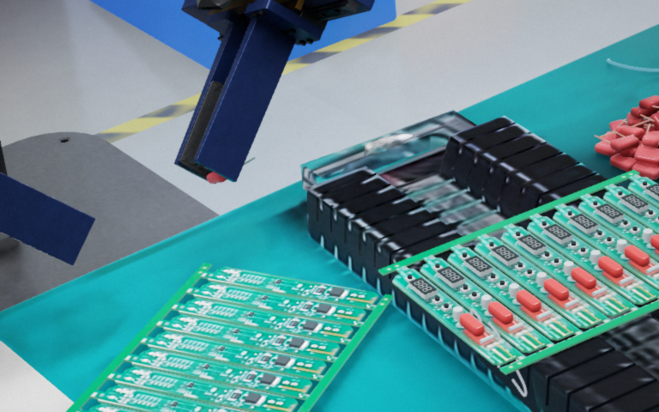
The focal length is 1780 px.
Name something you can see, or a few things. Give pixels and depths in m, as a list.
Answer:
- green circuit board panel [485,347]: 0.859 m
- red capacitor [648,152]: 1.050 m

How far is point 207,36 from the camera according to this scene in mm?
2904

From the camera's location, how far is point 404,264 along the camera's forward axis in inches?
36.64

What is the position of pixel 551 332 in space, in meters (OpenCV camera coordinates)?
(0.108, 0.062, 0.865)

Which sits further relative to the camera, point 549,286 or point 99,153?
point 99,153

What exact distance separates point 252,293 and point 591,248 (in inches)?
7.26

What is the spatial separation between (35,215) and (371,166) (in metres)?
0.242

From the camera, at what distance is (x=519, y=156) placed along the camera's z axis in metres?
1.025

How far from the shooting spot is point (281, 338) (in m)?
0.925

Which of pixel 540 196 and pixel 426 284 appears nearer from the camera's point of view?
pixel 426 284

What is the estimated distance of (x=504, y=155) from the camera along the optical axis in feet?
3.371

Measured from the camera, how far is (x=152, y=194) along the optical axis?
72.33 inches

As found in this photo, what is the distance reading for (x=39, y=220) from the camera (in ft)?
2.957

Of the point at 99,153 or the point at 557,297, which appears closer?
the point at 557,297

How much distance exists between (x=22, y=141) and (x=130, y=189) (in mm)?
185

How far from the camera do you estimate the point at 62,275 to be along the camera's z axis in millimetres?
1713

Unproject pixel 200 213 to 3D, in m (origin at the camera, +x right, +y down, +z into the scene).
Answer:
(-0.130, 0.007, 1.794)

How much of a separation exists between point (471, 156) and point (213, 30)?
1.879 m
